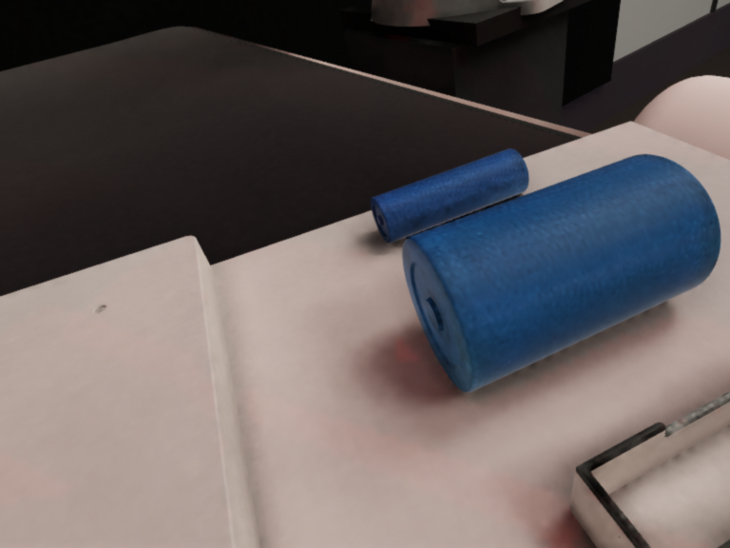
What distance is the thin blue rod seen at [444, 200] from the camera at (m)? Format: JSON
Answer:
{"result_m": 0.138}
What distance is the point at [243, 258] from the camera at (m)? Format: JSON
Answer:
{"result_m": 0.153}
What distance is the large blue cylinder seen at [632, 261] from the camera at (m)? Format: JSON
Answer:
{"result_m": 0.083}
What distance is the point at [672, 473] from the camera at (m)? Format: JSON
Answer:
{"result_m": 0.075}
